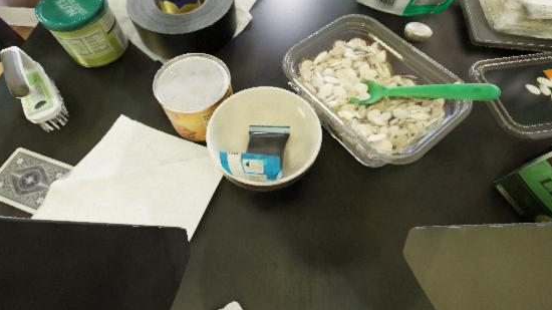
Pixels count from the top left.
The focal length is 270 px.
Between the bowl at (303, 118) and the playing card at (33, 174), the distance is 32 centimetres.
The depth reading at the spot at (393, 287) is 26 centimetres.
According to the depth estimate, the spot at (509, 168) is 32 centimetres from the camera.
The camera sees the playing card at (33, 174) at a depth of 31 centimetres.
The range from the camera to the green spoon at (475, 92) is 28 centimetres.
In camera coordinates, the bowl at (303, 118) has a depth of 30 centimetres.
